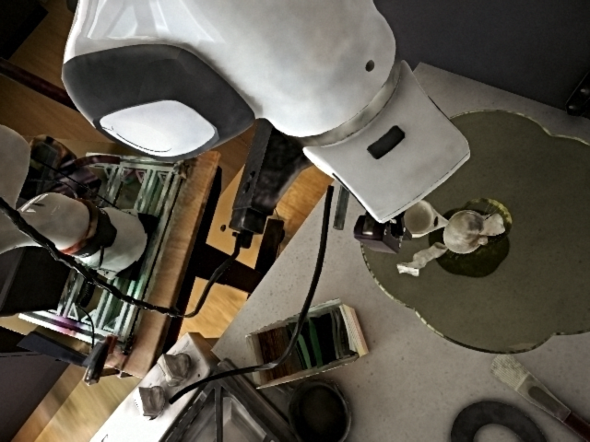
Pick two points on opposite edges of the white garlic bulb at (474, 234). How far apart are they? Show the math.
True size ≈ 4.5 cm
Edge pixels: (474, 211), (474, 250)
Size in pixels = 250 - 211 = 39 px
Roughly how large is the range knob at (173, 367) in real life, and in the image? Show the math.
True size ≈ 5.1 cm
Edge pixels: (173, 355), (175, 386)
Size in pixels = sqrt((175 - 173)^2 + (386 - 355)^2) = 31 px
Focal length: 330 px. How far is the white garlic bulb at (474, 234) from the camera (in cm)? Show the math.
Depth = focal length * true size / size in pixels = 330 * 4.5 / 39 = 38.1 cm
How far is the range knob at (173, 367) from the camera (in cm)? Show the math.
Depth = focal length * true size / size in pixels = 330 * 5.1 / 31 = 54.3 cm
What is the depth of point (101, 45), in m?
0.153
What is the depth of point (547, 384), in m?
0.435
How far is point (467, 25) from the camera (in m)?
0.513
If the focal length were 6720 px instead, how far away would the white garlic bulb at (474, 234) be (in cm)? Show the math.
Depth = focal length * true size / size in pixels = 6720 * 4.5 / 39 = 775.4 cm
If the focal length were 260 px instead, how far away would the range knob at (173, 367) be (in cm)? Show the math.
Depth = focal length * true size / size in pixels = 260 * 5.1 / 31 = 42.8 cm
